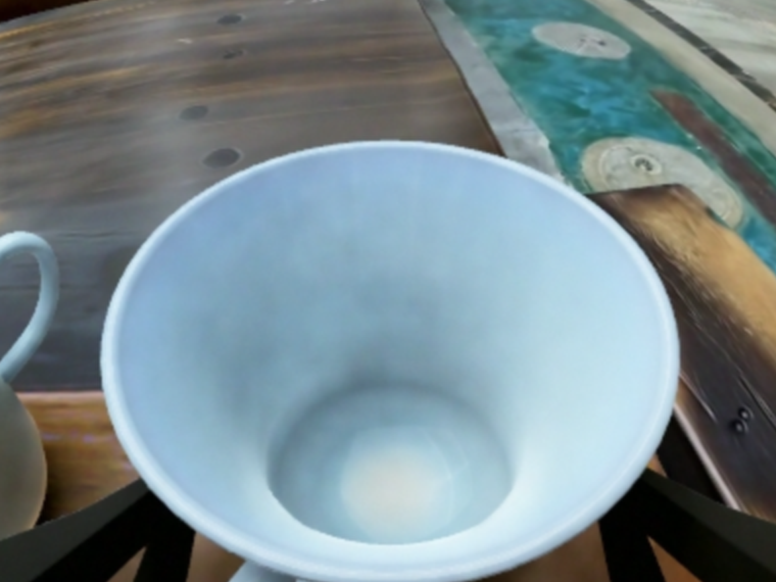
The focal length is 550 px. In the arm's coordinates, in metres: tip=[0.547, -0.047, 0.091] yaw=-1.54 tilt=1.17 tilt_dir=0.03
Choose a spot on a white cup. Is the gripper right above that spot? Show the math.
White cup: at (359, 449)
Spot straight below the gripper: (394, 520)
Offset right in the image ≈ -0.009 m
Offset up in the image ≈ 0.019 m
Image right, in the arm's axes = (cos(yaw), sin(yaw)) = (cos(-1.54), sin(-1.54)) = (0.031, -1.000)
Image up, in the arm's axes = (-sin(yaw), cos(yaw)) = (1.000, 0.031)
Move = offset right × image right + offset up × image up = -0.009 × (0.031, -1.000) + 0.019 × (1.000, 0.031) = (0.019, 0.010) m
Target = tip + move = (0.547, -0.047) + (0.019, 0.010) = (0.566, -0.037) m
Length of the move = √(0.019² + 0.010²) = 0.021 m
Lined up (within 0.02 m)? 0.021 ≥ 0.02, so no
